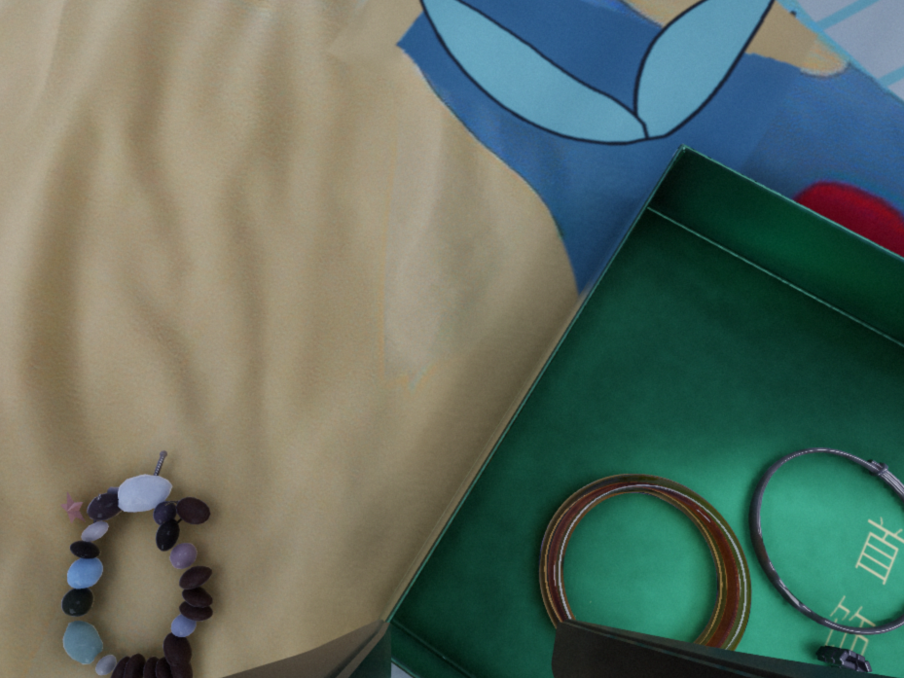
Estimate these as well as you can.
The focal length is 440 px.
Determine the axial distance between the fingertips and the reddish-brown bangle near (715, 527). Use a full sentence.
The along-axis distance from the fingertips to the reddish-brown bangle near (715, 527) works out to 7.4 centimetres.
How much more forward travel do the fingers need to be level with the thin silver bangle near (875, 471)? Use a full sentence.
Along the gripper's pointing direction, the thin silver bangle near (875, 471) lies ahead of the fingertips by 9.4 centimetres.
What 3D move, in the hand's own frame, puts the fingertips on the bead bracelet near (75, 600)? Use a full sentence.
Using the gripper's own axes, the move from the fingertips to the bead bracelet near (75, 600) is 13.2 centimetres left, 5.3 centimetres down and 6.3 centimetres forward.
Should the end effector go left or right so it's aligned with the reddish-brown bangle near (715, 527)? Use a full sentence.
With respect to the fingers, the reddish-brown bangle near (715, 527) is located on the right.
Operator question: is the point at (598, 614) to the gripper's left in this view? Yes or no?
no
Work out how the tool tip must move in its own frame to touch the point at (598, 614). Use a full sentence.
The TCP reaches the point at (598, 614) after a tool-frame translation of 5.9 centimetres right, 6.3 centimetres down and 6.7 centimetres forward.
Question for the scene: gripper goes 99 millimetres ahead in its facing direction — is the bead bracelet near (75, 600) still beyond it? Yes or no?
no
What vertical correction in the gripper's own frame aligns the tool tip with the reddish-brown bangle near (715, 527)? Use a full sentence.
In the tool frame, the vertical correction needed to align with the reddish-brown bangle near (715, 527) is 3.0 centimetres down.
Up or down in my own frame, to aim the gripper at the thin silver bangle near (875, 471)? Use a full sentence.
In the gripper frame, the vertical direction toward the thin silver bangle near (875, 471) is down.
